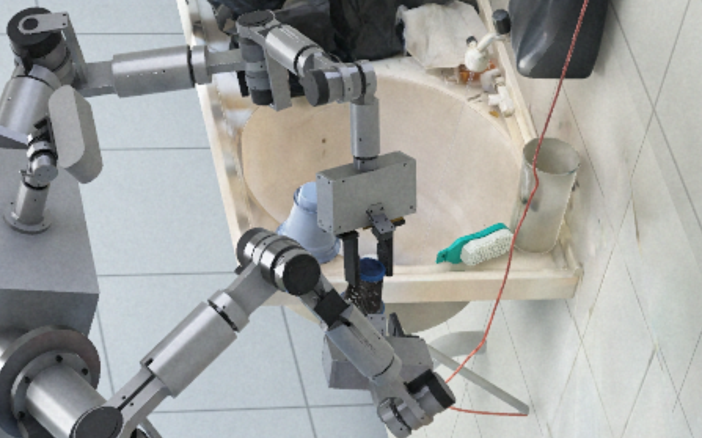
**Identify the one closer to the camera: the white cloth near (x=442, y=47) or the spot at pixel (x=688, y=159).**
spot at pixel (x=688, y=159)

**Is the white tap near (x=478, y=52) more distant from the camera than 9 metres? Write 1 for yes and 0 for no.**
0

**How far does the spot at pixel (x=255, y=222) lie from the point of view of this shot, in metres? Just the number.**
4.8

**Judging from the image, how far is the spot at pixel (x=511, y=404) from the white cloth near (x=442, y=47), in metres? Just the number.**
0.6

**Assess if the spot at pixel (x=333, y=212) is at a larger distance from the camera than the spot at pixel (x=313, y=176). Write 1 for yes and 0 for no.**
0

